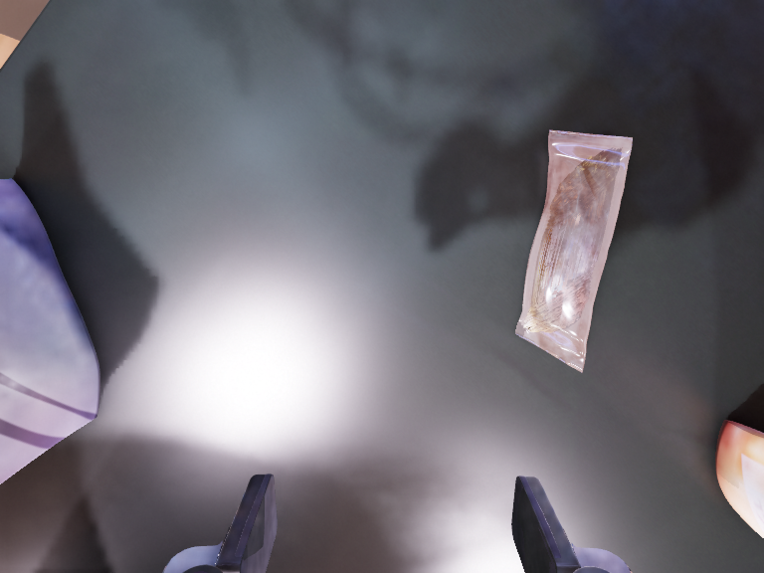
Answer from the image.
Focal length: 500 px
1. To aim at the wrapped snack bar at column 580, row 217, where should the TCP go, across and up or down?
10.3 centimetres right, 7.1 centimetres up
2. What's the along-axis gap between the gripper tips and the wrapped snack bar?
12.9 centimetres
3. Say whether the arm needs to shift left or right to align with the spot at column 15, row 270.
left
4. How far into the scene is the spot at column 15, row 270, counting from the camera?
27.0 centimetres
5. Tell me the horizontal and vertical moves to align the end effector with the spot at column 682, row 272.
17.1 centimetres right, 3.7 centimetres up
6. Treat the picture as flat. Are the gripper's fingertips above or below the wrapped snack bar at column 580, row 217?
below
